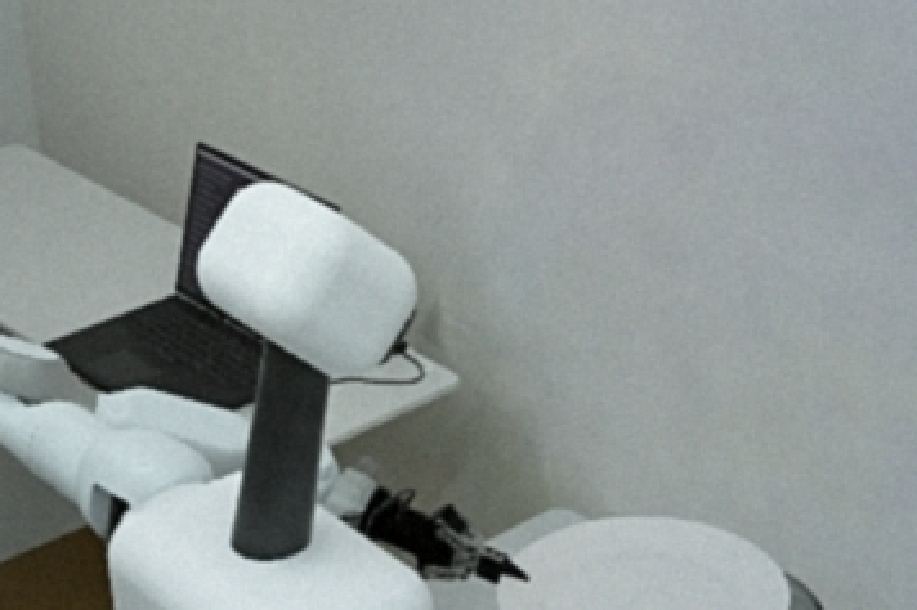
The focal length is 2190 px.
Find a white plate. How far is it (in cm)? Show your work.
Location: (616, 606)
Edge pixels: (497, 595), (790, 595)
Size in the image = 790 − 497 = 293 px
Actual size ≈ 31.7 cm
Depth = focal length × actual size / size in the image = 2190 × 31.7 / 293 = 236.9 cm
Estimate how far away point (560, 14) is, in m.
2.879
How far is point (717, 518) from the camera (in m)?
2.974
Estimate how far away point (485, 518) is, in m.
3.439
